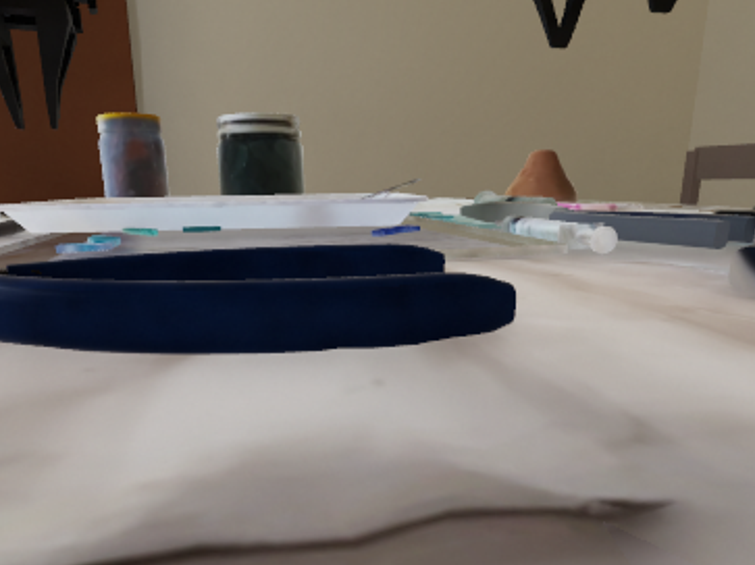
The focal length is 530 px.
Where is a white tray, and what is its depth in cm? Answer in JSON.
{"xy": [115, 208], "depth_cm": 31.7}
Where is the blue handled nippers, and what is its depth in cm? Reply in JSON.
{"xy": [171, 291], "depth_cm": 10.4}
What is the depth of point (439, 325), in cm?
10.8
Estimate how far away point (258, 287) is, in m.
0.104
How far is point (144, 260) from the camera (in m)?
0.145
